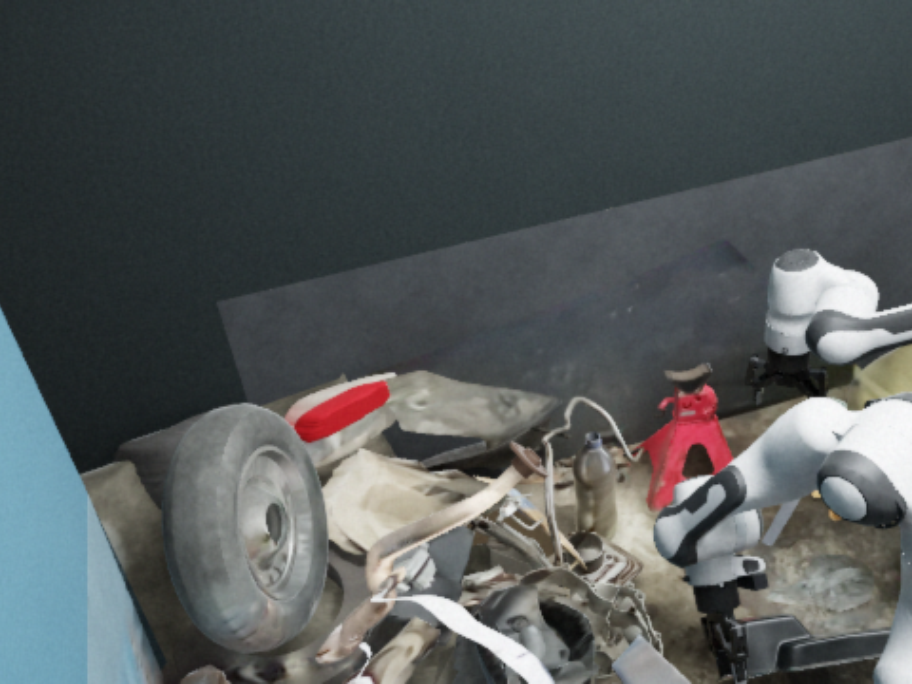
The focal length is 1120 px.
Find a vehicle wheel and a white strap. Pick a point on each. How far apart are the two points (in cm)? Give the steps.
Vehicle wheel: at (240, 500), depth ~ 167.6 cm
White strap: at (496, 641), depth ~ 157.9 cm
Offset in the image plane ~ 42.9 cm
Depth offset = 167.6 - 157.9 = 9.7 cm
Straight-line distance = sqrt(offset in the image plane**2 + depth offset**2) = sqrt(42.9**2 + 9.7**2) = 44.0 cm
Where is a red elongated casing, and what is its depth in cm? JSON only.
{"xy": [342, 409], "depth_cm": 193.4}
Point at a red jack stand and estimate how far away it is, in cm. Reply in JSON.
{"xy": [667, 439], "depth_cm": 226.3}
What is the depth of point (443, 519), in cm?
166.9
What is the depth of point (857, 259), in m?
2.299
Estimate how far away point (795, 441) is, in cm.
154.3
